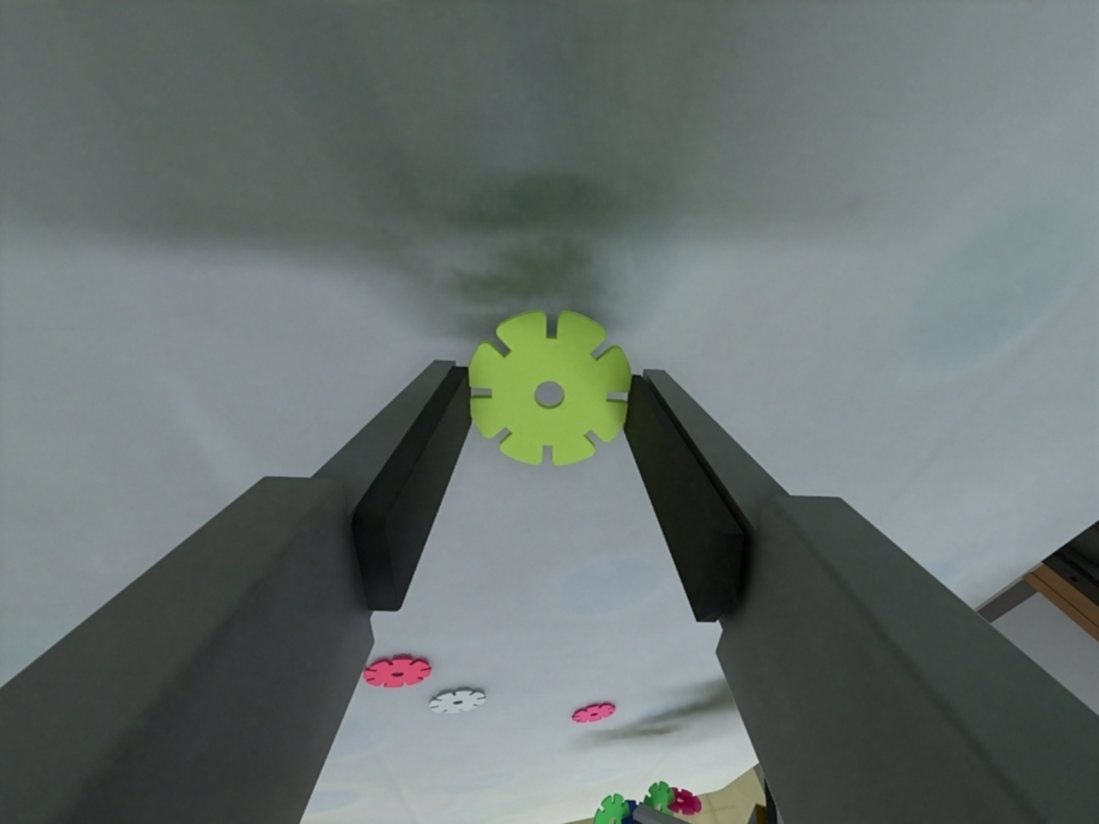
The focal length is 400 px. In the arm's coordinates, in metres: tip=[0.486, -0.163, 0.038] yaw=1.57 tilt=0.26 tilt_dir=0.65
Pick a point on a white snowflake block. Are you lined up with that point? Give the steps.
White snowflake block: pixel (439, 702)
Where the gripper would land: (530, 333)
Error right in the image ≈ -0.049 m
Error up in the image ≈ -0.231 m
Image right, in the arm's axes = (cos(yaw), sin(yaw)) = (cos(1.57), sin(1.57)) = (0.001, 1.000)
Image up, in the arm's axes = (-sin(yaw), cos(yaw)) = (-1.000, 0.001)
Move = error right × image right + error up × image up = -0.049 × (0.001, 1.000) + (-0.231) × (-1.000, 0.001) = (0.231, -0.049) m
Target = tip + move = (0.486, -0.163) + (0.231, -0.049) = (0.717, -0.212) m
Distance to move = √(0.231² + (-0.049)²) = 0.236 m
Lined up (within 0.02 m)? 0.236 ≥ 0.02, so no
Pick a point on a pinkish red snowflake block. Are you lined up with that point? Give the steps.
Pinkish red snowflake block: pixel (420, 666)
Where the gripper would land: (530, 333)
Error right in the image ≈ -0.053 m
Error up in the image ≈ -0.179 m
Image right, in the arm's axes = (cos(yaw), sin(yaw)) = (cos(1.57), sin(1.57)) = (0.001, 1.000)
Image up, in the arm's axes = (-sin(yaw), cos(yaw)) = (-1.000, 0.001)
Move = error right × image right + error up × image up = -0.053 × (0.001, 1.000) + (-0.179) × (-1.000, 0.001) = (0.179, -0.053) m
Target = tip + move = (0.486, -0.163) + (0.179, -0.053) = (0.665, -0.216) m
Distance to move = √(0.179² + (-0.053)²) = 0.187 m
Lined up (within 0.02 m)? 0.187 ≥ 0.02, so no
